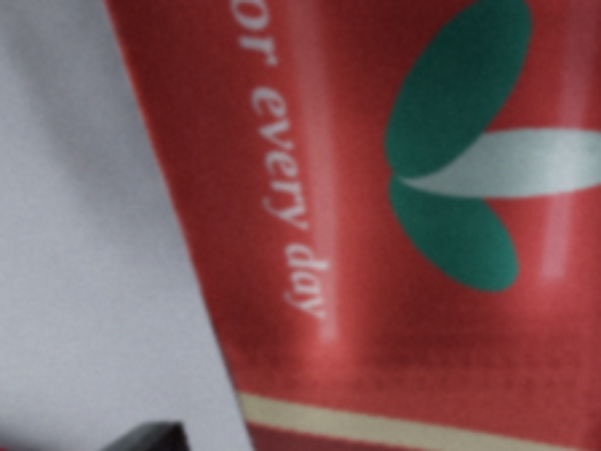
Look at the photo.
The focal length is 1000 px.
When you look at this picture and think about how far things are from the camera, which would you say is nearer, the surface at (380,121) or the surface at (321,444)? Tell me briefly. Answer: The surface at (380,121) sits closer.
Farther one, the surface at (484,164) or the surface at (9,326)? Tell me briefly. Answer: The surface at (9,326), it's more distant.
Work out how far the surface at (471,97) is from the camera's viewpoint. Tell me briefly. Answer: 8.7 cm or so.
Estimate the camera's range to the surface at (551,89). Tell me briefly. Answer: Estimated at 8.6 cm.
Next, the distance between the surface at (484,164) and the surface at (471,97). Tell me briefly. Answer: That's roughly 0.8 cm.
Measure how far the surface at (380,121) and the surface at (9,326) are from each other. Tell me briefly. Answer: Looks like 11.1 cm.
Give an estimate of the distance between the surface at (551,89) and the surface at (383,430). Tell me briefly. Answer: Estimated: 5.8 cm.
